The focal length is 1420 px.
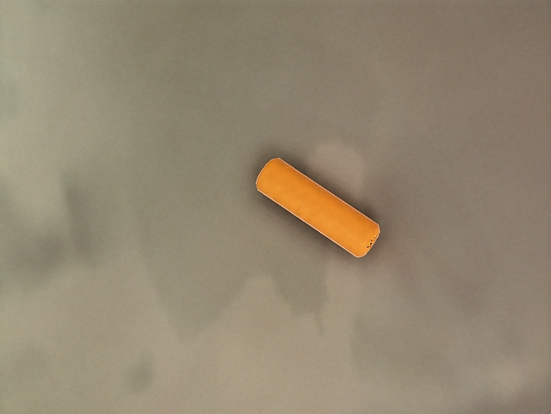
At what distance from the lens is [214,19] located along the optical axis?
1.634ft

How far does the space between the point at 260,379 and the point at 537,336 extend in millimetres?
91

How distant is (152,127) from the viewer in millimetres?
490

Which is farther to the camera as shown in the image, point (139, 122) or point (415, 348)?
point (139, 122)

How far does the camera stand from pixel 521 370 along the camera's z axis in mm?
456

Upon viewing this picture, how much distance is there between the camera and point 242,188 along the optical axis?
481 mm

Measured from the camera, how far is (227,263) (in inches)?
18.68

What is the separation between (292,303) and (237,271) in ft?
0.071

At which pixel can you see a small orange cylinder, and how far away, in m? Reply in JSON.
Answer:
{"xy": [343, 220], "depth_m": 0.461}

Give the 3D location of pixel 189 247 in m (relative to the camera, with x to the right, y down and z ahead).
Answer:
(-0.029, 0.013, 0.477)

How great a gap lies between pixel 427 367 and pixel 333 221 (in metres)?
0.056

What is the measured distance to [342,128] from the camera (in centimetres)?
48.3

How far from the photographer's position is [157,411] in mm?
464

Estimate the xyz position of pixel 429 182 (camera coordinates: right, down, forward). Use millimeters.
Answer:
(52, -8, 475)

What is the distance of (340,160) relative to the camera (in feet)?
1.575
